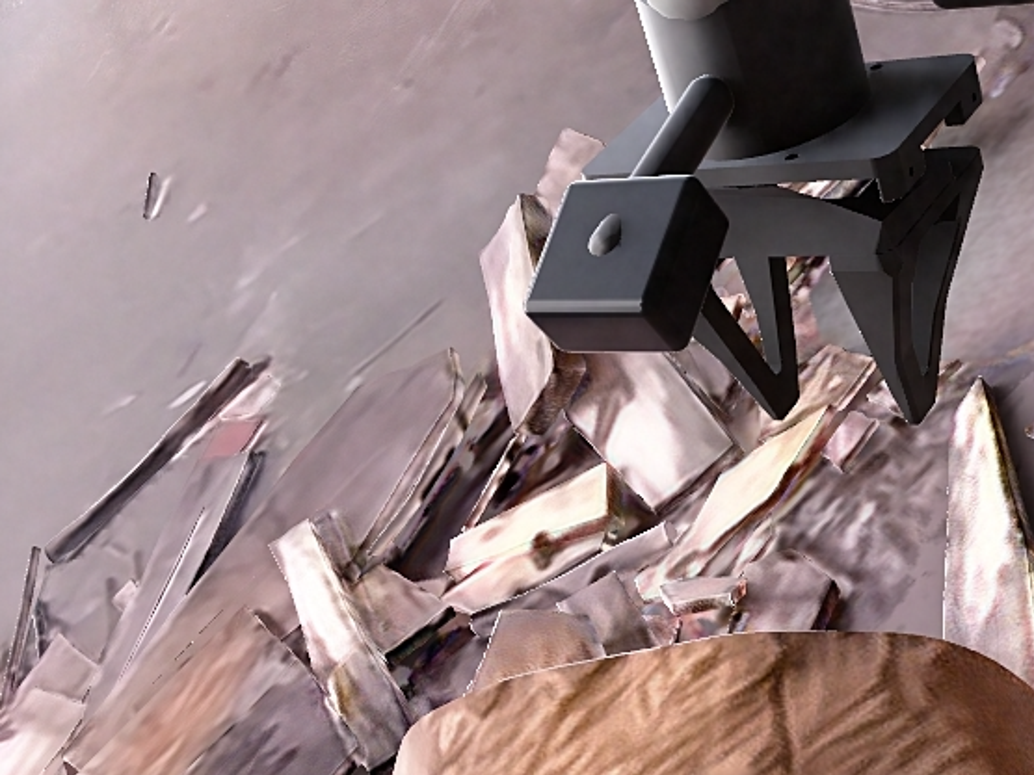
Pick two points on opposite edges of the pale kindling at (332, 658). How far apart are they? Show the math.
Real size ≈ 2.6 cm
Endpoints: (312, 669), (369, 640)
Size in the image = √((369 - 312)² + (669 - 640)²) = 64 px
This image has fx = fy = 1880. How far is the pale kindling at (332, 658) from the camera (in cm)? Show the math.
Distance from the camera = focal length · real size / size in the image = 1880 · 2.6 / 64 = 76.4 cm
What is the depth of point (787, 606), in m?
0.642
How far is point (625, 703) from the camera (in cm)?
42.6
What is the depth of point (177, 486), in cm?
98.9
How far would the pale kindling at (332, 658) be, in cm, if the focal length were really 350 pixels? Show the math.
Distance from the camera = focal length · real size / size in the image = 350 · 2.6 / 64 = 14.2 cm
